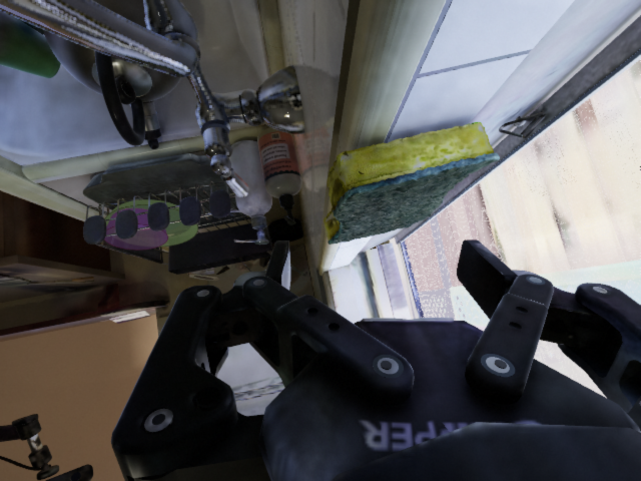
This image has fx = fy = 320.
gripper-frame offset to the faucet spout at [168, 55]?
4.8in to the left, 3.9in up and 3.1in forward

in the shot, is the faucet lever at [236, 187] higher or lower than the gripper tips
Higher

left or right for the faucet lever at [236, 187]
Left

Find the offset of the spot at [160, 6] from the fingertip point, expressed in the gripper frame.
5.1in to the left, 5.0in up and 3.7in forward

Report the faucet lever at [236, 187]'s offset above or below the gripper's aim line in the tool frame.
0.6in down

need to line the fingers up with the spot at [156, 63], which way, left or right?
Left

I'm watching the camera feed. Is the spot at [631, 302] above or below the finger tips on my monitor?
Below

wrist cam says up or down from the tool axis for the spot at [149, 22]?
Up

